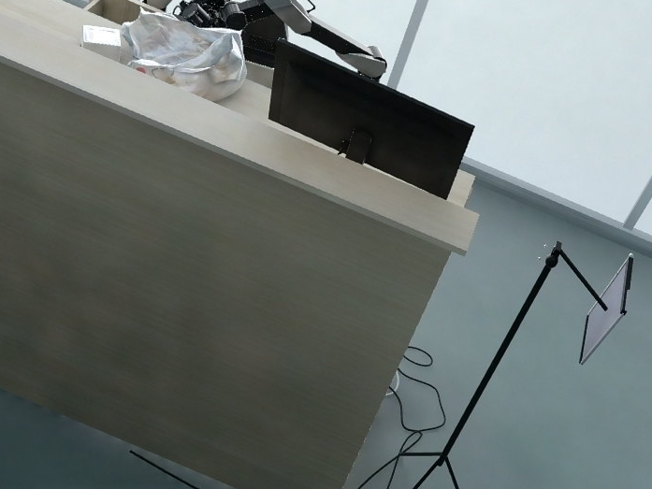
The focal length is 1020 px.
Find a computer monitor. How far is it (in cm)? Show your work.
Position in the image: (364, 104)
Opposite edges: (272, 79), (460, 164)
Apparent size = √((460 - 272)² + (164 - 79)²) = 206 px
True size ≈ 49.8 cm
Distance = focal length × true size / apparent size = 1020 × 49.8 / 206 = 246.6 cm
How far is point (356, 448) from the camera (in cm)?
281.4
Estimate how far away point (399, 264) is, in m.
2.396
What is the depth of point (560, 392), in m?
3.776
